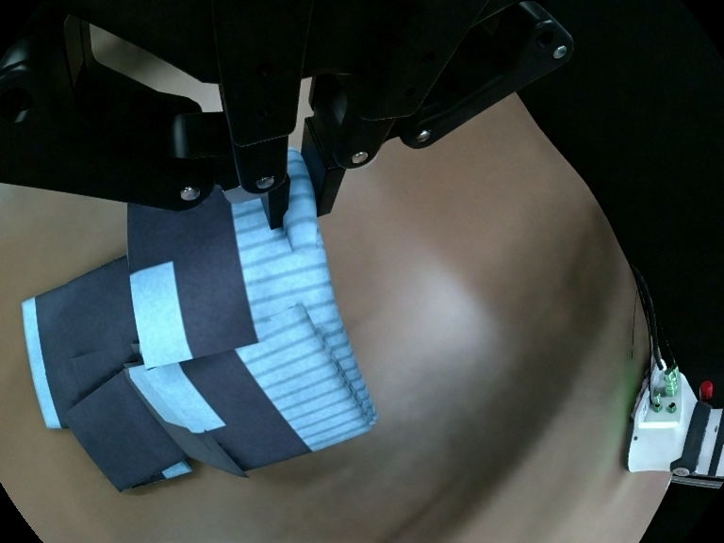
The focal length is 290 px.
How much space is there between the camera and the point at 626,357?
314 mm

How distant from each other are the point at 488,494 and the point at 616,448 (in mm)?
305

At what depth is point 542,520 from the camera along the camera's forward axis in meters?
0.220

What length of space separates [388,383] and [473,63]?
0.686ft

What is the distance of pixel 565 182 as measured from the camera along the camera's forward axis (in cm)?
33.6

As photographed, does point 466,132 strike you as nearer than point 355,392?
No

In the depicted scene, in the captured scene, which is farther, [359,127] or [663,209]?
[663,209]

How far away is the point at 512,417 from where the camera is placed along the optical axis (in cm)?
23.5

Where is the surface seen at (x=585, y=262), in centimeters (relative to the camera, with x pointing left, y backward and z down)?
(-30.7, -31.3, -1.2)

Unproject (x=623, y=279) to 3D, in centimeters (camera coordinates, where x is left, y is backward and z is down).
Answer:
(-43.9, -34.4, 1.3)

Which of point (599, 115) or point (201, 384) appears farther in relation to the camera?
point (599, 115)

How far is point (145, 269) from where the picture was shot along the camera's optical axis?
94 millimetres

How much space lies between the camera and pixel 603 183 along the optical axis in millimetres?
331

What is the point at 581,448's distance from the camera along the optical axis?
25.5 centimetres

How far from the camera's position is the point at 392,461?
199 millimetres

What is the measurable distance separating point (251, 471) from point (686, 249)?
2.070 ft

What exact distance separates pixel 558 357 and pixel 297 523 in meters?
0.312

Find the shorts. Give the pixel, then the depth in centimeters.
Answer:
(192, 319), 9.5 centimeters
